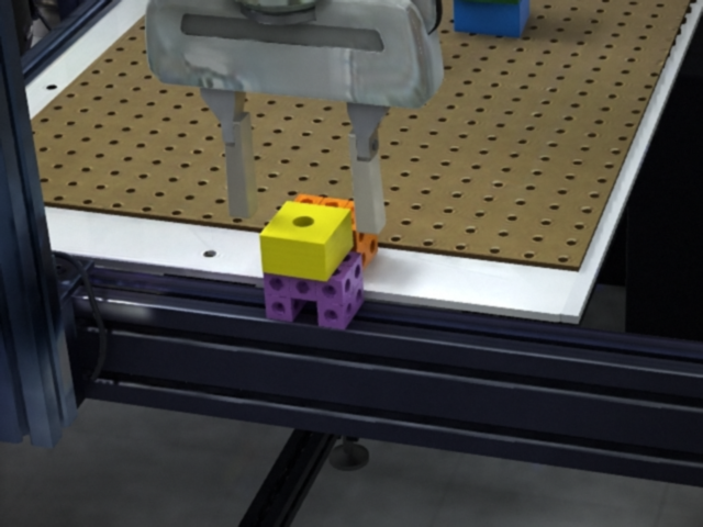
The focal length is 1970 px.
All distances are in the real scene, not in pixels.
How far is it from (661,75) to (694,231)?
1271mm

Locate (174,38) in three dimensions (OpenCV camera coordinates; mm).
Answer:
(-118, -150, 1315)

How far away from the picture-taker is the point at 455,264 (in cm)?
143.9

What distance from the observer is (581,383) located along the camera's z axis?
1352 mm

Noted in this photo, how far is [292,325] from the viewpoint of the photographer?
4.560ft

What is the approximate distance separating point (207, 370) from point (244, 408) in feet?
0.130

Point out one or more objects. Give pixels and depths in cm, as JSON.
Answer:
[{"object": "yellow block", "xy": [301, 234], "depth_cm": 135.6}, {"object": "blue block", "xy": [468, 15], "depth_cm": 178.4}, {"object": "purple block", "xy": [289, 295], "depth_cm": 138.0}]

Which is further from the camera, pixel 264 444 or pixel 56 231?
pixel 264 444

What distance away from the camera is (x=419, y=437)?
1403mm

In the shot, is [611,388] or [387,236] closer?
[611,388]

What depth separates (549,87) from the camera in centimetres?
168.5

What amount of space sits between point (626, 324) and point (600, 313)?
188 mm

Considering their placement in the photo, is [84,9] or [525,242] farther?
[84,9]

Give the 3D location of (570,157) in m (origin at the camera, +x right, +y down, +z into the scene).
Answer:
(0.174, -0.084, 1.569)

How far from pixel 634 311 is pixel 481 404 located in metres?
1.716

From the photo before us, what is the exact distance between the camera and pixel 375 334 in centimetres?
137.3

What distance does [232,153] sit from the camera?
1354 millimetres

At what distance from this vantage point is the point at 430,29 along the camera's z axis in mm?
1259
